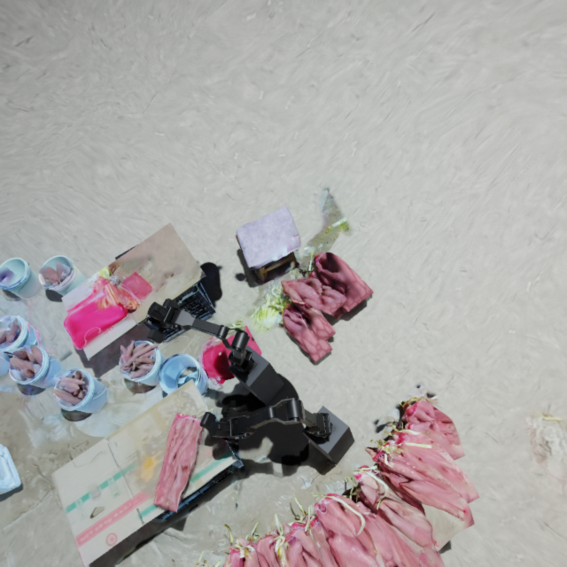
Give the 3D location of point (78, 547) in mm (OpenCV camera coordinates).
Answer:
(-862, 1112, 2190)

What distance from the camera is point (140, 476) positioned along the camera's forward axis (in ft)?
7.454

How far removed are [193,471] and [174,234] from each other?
4.079 feet

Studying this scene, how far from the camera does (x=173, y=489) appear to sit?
213.2cm

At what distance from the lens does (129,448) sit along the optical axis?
2.338m

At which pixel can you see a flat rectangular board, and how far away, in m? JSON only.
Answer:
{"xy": [148, 283], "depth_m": 2.709}

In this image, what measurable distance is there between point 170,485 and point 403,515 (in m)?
0.934

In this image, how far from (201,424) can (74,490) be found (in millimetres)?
729

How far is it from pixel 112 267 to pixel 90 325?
336 mm

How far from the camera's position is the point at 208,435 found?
229.5 cm

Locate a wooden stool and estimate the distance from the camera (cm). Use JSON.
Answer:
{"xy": [255, 244], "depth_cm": 276.3}

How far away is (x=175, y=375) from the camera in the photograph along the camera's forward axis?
2.739m

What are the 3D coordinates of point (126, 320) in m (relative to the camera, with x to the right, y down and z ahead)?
(-0.799, 0.187, 2.645)

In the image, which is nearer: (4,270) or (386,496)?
(386,496)

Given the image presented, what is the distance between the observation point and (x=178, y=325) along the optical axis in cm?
200.8

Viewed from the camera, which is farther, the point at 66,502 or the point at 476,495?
the point at 66,502

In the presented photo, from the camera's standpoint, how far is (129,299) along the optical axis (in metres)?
2.690

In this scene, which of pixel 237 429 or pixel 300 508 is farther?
pixel 300 508

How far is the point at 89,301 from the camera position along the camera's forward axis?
107.19 inches
